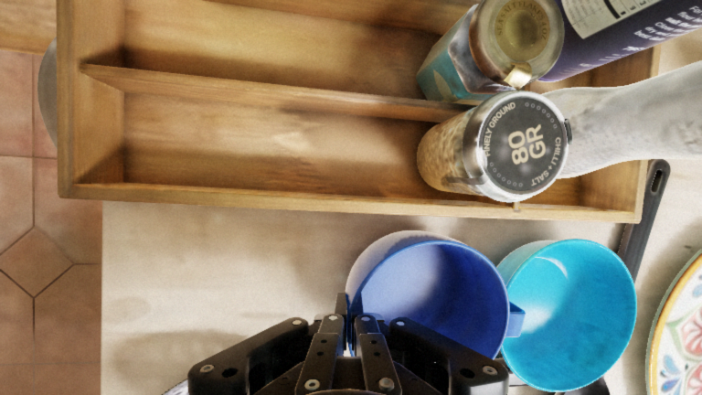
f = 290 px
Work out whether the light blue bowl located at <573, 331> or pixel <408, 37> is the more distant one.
Looks like the light blue bowl located at <573, 331>.

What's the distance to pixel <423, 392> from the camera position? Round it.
Looks like 11 cm.

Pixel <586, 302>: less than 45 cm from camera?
Yes.

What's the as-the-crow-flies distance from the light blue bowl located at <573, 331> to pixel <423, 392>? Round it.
roughly 23 cm

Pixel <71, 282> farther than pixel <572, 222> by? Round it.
Pixel <71, 282> sits 78 cm further back.

